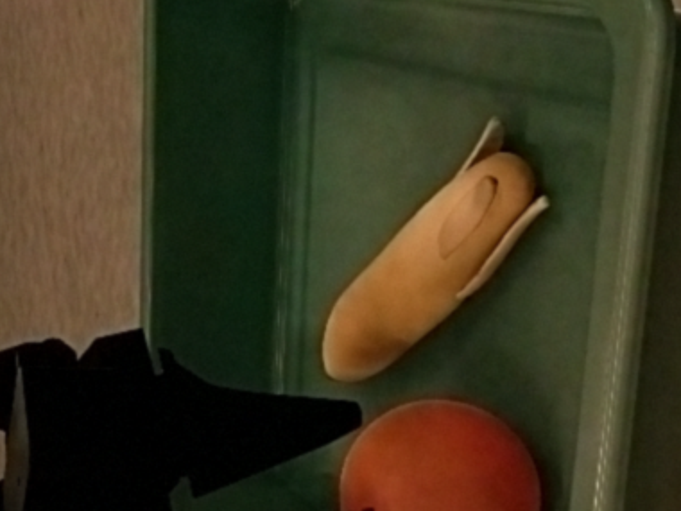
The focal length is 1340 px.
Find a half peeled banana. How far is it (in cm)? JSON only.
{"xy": [448, 221], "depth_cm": 47.6}
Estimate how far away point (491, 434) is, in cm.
46.4
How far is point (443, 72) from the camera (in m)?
0.518
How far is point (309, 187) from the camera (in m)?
0.625
